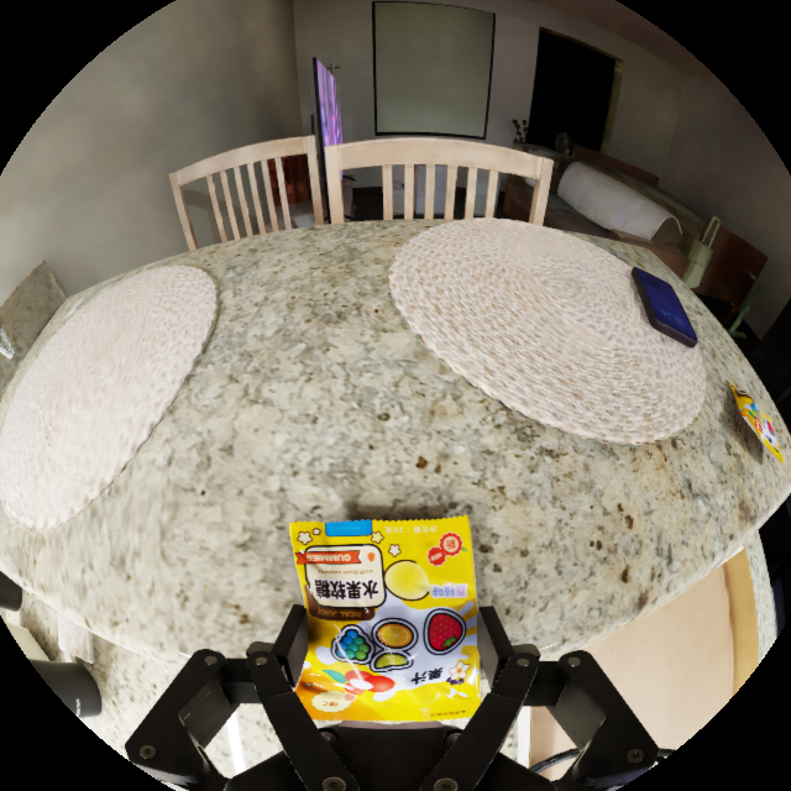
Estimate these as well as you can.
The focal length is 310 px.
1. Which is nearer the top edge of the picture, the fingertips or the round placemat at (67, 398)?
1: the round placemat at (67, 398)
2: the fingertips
1: the round placemat at (67, 398)
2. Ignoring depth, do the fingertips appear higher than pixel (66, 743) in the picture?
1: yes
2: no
1: yes
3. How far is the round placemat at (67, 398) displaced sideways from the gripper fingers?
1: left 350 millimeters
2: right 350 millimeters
1: left 350 millimeters
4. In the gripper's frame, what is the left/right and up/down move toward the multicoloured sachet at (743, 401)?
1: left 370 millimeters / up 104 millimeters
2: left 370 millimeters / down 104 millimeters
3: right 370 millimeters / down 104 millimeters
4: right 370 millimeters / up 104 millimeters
4: right 370 millimeters / up 104 millimeters
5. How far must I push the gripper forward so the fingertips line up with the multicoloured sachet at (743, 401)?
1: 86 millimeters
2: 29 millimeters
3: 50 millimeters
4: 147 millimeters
3: 50 millimeters
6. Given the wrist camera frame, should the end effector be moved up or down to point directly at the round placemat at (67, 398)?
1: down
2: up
2: up
